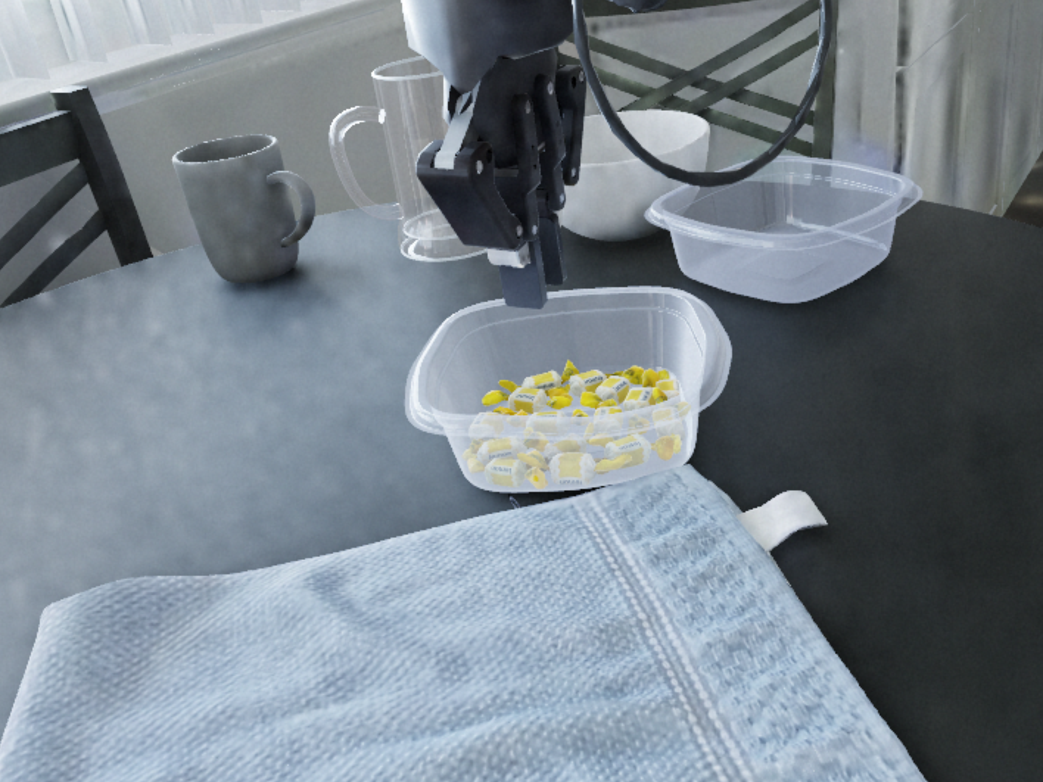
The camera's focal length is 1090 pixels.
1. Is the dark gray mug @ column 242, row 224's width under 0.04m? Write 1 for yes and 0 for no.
0
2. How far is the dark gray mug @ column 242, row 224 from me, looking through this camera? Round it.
I'd estimate 0.90m.
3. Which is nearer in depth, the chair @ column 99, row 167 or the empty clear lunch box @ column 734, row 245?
The empty clear lunch box is in front.
